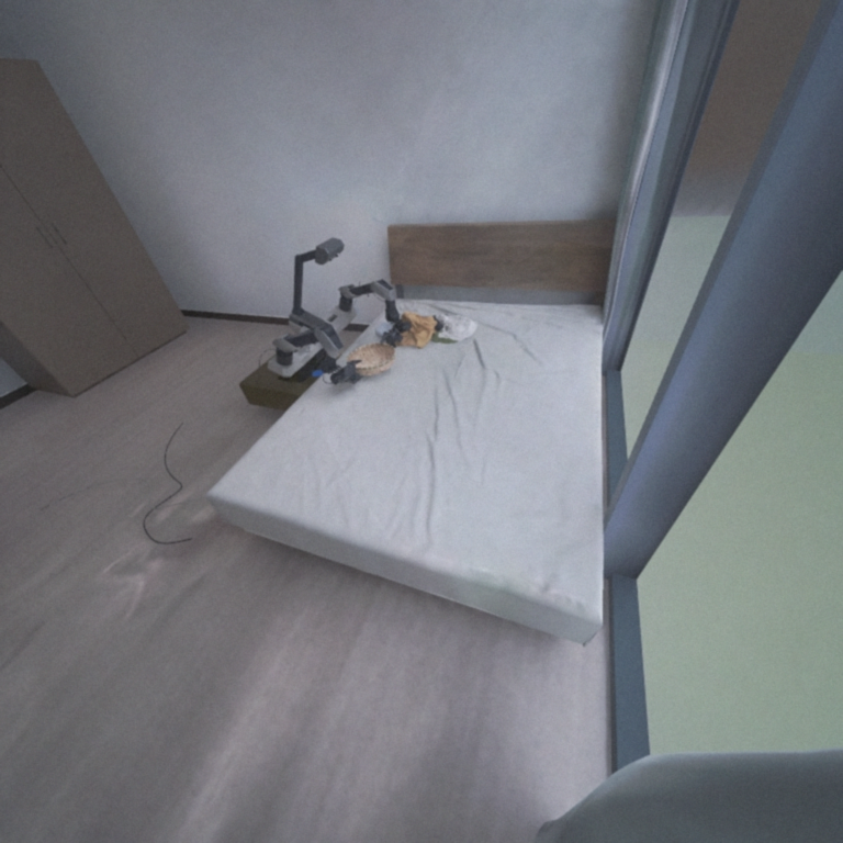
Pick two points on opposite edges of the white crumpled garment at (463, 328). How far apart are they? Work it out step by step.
Actual span: about 21.6 cm
Opposite edges: (443, 328), (477, 328)
Apparent span = 477 - 443 = 34 px
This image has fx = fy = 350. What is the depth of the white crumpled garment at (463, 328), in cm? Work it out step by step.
Distance = focal length * actual span / apparent span = 350 * 21.6 / 34 = 222.4 cm
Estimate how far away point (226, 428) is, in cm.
238.2
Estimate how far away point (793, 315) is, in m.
0.655
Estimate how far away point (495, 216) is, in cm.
229.6
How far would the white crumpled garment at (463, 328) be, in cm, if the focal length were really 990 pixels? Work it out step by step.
Distance = focal length * actual span / apparent span = 990 * 21.6 / 34 = 628.9 cm
